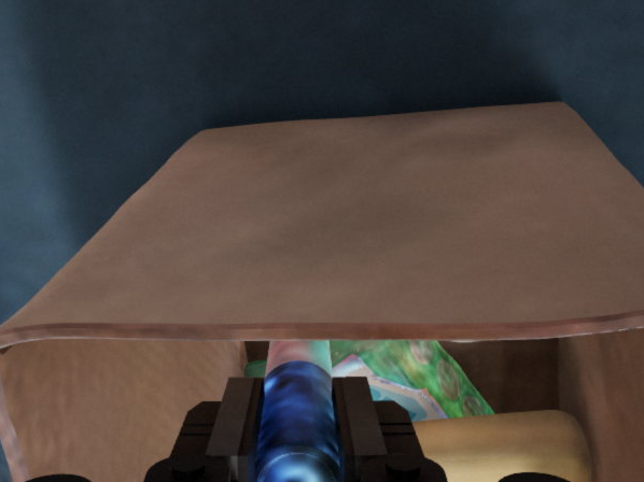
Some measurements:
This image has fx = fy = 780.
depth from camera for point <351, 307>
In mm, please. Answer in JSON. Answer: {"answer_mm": 137}
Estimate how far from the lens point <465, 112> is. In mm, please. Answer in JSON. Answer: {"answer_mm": 261}
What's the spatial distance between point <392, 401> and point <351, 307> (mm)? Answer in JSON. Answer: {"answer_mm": 26}
